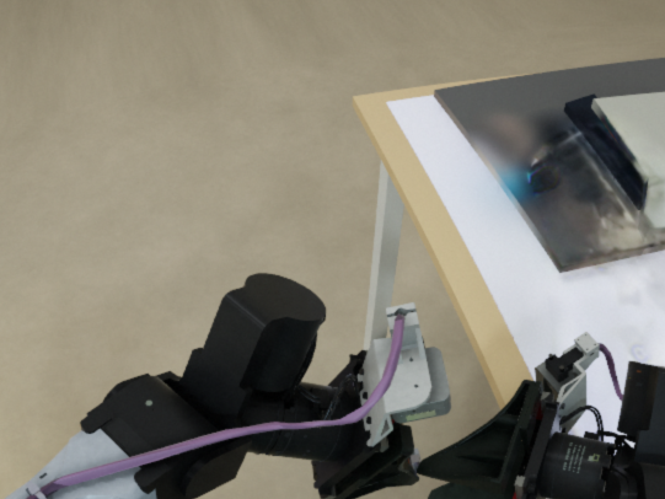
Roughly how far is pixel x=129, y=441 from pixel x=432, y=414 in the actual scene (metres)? 0.201 m.
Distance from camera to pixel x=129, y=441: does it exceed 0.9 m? No.
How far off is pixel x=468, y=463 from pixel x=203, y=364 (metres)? 0.251 m.
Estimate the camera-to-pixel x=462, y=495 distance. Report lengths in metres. 0.645 m.
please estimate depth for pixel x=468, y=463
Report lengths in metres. 0.602 m.
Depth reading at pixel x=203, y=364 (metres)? 0.484 m.
